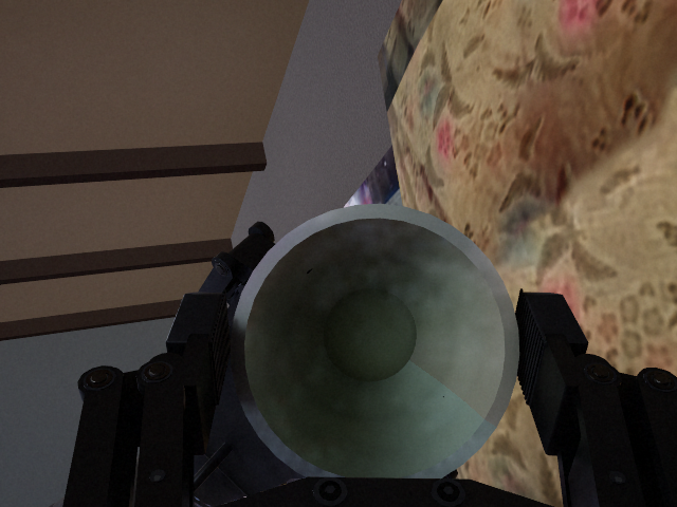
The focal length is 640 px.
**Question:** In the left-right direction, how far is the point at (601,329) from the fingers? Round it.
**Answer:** Best guess: 19 cm to the right.

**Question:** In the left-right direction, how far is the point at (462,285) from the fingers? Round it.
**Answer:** Best guess: 2 cm to the right.

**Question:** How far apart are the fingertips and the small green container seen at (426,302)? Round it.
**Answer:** About 2 cm straight-line.

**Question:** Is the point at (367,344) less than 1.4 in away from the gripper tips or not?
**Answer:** Yep

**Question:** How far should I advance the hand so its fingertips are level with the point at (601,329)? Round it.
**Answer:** Looks like 27 cm.

